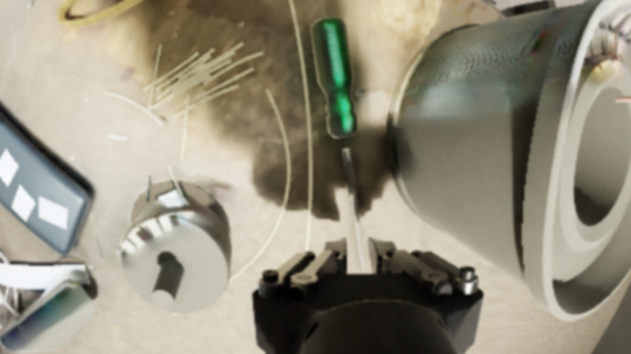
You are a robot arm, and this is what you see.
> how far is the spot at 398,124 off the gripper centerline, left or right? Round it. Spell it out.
Right: three centimetres.
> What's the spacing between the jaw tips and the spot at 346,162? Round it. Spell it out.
Six centimetres.
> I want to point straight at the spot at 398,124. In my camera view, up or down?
Up.
